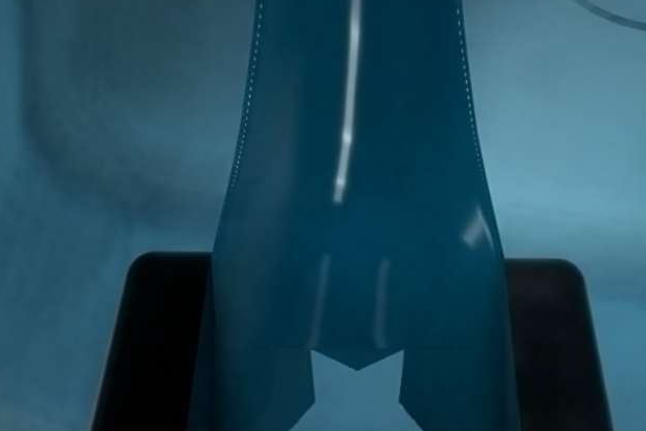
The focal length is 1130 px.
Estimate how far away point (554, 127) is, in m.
0.21
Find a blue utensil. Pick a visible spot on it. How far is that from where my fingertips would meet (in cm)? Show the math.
Where the fingertips would meet: pixel (357, 322), depth: about 9.9 cm
Blue utensil: pixel (351, 37), depth: about 8.9 cm
Ahead = object depth - fingertip depth = 8.9 - 9.9 = -1.0 cm
Right of the fingertips: about 0.0 cm
Down from the fingertips: about -2.3 cm
Total distance = sqrt(ahead^2 + right^2 + down^2) = sqrt((-1.0)^2 + 0.0^2 + (-2.3)^2) = 2.5 cm
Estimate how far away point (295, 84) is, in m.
0.09
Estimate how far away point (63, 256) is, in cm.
19.8
